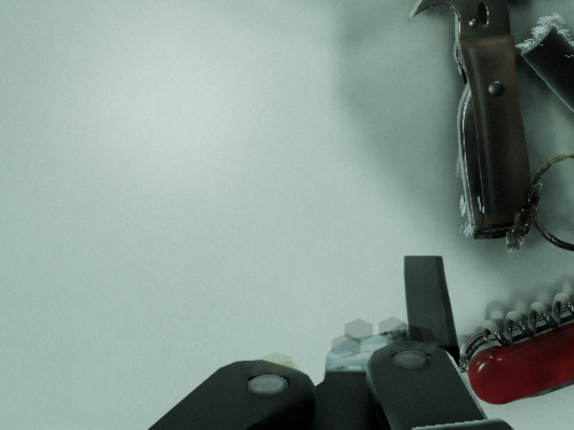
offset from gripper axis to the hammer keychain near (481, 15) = 2 mm left / 43 mm up
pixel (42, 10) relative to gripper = 108 mm left / 44 mm up / 78 mm forward
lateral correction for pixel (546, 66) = right
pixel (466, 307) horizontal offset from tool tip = 3 mm left
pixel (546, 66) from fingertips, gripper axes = 14 mm right / 31 mm up / 71 mm forward
